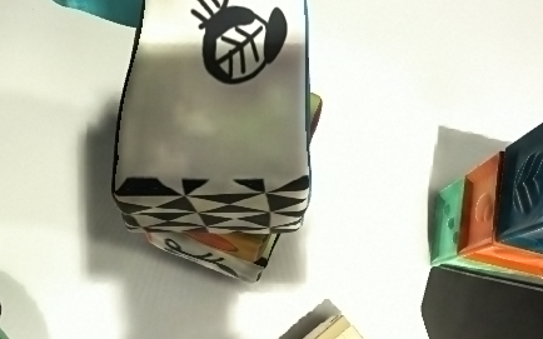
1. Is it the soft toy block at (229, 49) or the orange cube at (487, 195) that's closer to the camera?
soft toy block
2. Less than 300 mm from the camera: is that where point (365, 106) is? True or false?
False
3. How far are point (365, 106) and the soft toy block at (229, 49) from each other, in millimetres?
267
